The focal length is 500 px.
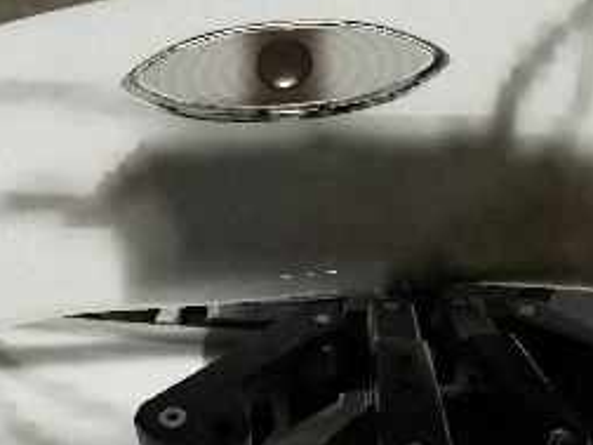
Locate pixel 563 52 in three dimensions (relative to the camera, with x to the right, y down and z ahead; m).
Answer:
(0.088, -0.057, 0.142)

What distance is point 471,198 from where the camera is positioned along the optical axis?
13.2cm

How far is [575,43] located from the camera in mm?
143

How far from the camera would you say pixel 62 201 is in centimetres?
13.7

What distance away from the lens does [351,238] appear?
0.428 ft

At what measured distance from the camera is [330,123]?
0.455 feet

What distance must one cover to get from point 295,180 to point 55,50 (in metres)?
0.096

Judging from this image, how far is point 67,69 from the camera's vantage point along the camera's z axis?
5.80 inches

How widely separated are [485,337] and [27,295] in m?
0.124

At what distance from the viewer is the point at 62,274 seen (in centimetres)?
13.1

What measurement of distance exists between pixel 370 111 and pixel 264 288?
0.190ft

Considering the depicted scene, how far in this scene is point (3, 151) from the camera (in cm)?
14.2

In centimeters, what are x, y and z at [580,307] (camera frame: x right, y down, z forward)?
(16.1, 4.8, 24.9)

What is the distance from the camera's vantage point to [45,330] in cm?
16.6

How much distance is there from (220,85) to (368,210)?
0.185 feet

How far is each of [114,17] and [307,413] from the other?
0.137 meters

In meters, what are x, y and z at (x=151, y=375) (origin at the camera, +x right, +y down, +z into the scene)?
(-0.050, 0.052, 0.161)
